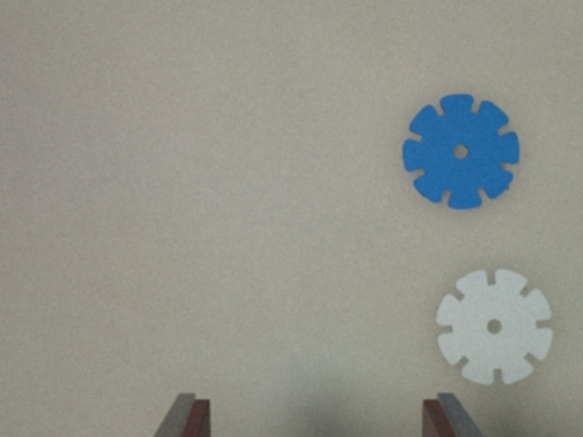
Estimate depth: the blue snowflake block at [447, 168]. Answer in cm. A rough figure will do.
24 centimetres
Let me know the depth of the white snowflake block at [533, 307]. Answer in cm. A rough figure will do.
23 centimetres
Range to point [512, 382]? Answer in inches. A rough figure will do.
9 inches
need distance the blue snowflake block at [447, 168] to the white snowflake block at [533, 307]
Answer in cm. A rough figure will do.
5 centimetres
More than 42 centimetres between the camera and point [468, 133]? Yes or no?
no
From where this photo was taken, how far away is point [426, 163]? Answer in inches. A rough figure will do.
9 inches
